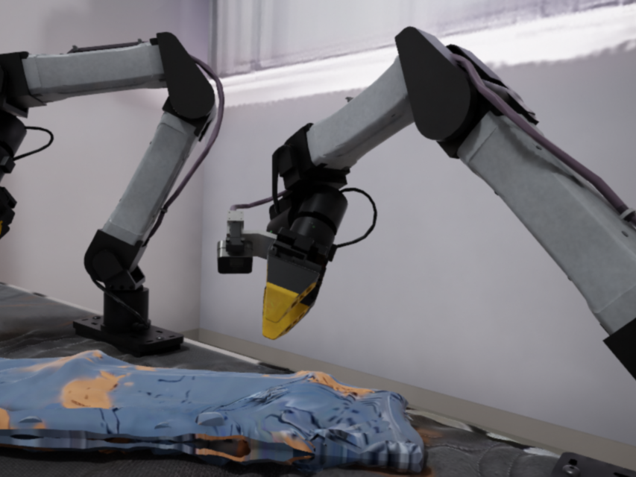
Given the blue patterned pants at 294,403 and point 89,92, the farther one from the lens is point 89,92.
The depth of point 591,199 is 346 millimetres.
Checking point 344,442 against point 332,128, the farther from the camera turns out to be point 332,128.
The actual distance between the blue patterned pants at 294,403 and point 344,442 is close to 60 millimetres.
